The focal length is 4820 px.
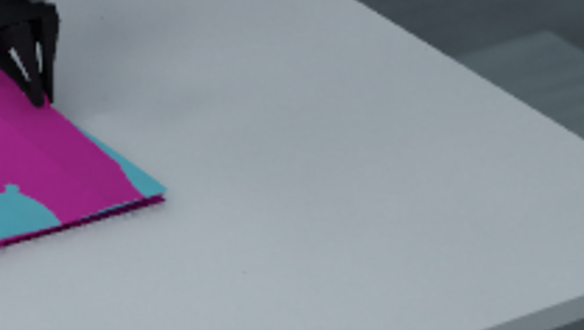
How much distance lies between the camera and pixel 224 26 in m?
4.546

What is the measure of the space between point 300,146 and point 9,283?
36.8cm

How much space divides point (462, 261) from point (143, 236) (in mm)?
277

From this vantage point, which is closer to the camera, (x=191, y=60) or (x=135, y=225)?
(x=135, y=225)

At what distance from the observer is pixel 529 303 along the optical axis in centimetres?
410.7

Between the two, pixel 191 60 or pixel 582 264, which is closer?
pixel 582 264

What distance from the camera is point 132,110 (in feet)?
14.388

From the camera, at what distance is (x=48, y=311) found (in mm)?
4054

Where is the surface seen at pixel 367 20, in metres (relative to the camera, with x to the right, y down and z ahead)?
(0.072, -0.137, 4.571)

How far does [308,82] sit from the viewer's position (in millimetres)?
4452

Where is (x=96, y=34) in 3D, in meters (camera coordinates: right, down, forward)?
(-0.184, -0.122, 4.517)

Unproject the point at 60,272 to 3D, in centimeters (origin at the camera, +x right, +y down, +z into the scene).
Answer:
(-19.8, 9.2, 411.4)

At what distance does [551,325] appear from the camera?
162.04 inches

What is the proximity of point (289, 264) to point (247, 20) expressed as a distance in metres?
0.470

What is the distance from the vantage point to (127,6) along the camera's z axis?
4.573 m

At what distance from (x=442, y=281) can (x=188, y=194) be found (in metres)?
0.260

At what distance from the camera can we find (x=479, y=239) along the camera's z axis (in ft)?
13.788

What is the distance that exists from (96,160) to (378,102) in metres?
0.301

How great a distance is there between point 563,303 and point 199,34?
1.887 ft

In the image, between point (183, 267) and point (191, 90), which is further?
point (191, 90)

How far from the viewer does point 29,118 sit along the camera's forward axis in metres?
4.319
